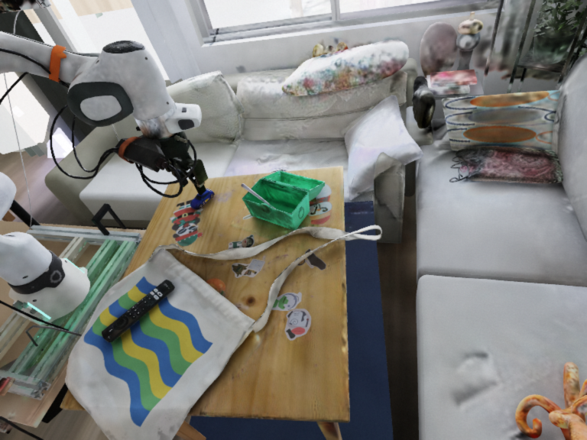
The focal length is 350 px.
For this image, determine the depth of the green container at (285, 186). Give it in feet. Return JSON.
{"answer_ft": 2.7}
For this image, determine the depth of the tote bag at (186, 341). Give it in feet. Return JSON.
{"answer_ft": 2.1}
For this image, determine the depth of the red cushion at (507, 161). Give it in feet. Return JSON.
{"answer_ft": 4.9}
